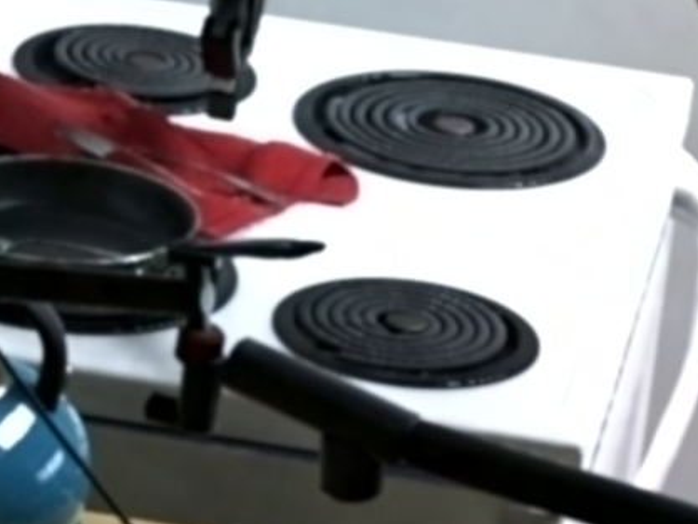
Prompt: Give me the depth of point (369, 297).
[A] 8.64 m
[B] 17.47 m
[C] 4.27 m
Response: [C] 4.27 m

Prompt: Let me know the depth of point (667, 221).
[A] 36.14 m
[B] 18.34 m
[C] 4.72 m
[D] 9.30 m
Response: [C] 4.72 m

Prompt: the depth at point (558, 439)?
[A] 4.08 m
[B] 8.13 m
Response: [A] 4.08 m

